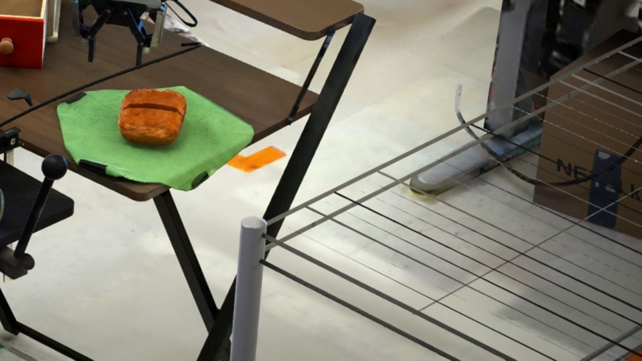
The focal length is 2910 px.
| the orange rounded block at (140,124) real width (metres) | 0.10 |
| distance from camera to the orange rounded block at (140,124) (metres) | 4.39 |
